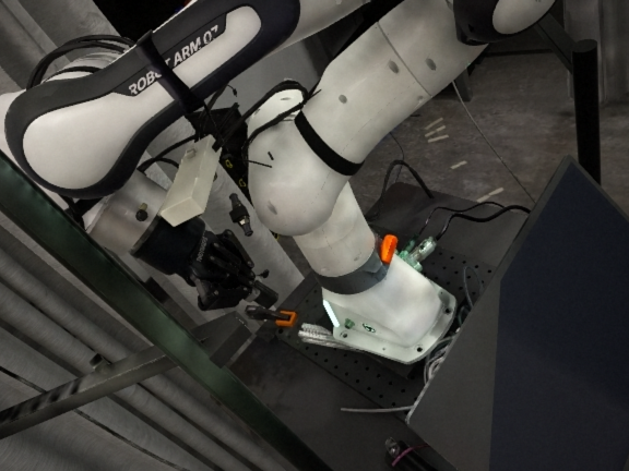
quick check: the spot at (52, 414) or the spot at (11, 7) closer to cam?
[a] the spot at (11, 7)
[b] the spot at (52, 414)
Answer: b
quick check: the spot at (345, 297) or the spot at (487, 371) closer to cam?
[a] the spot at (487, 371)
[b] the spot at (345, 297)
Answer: a
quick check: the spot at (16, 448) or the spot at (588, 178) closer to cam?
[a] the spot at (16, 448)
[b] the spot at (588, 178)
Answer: b
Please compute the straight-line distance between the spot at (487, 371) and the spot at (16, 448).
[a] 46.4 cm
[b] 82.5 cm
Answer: b
